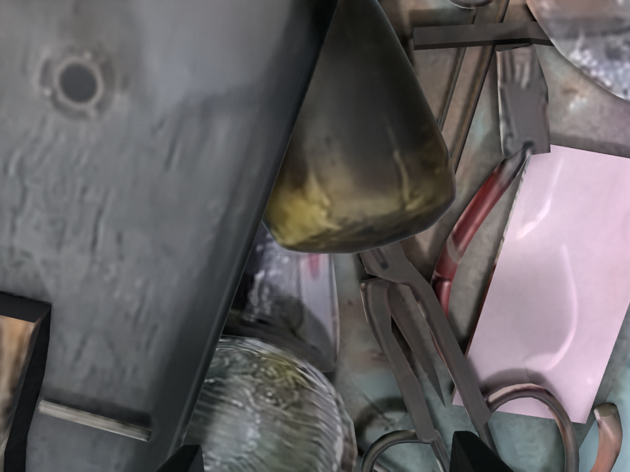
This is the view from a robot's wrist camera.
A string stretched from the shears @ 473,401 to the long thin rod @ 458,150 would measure 9.6cm.
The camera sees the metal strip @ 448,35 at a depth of 22.3cm.
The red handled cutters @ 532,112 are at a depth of 22.5cm.
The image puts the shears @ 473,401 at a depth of 25.4cm.
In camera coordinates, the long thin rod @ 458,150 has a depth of 23.7cm.
